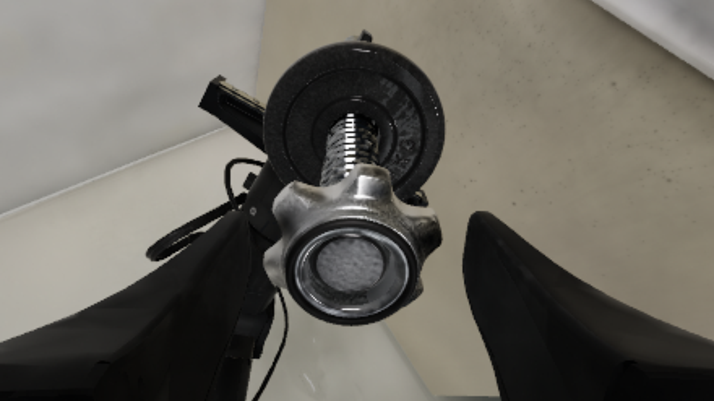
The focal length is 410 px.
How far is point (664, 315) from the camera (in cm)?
35.0
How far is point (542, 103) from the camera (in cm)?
36.1
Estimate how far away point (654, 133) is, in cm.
29.9
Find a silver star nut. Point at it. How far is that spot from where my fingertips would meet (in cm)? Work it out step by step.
Where the fingertips would meet: at (358, 239), depth ≈ 12.5 cm
Silver star nut: at (378, 215), depth ≈ 11.1 cm
Ahead = object depth - fingertip depth = 11.1 - 12.5 = -1.4 cm
Right of the fingertips ≈ 0.5 cm
Down from the fingertips ≈ -0.9 cm
Distance = √(ahead² + right² + down²) = √((-1.4)² + 0.5² + (-0.9)²) = 1.7 cm
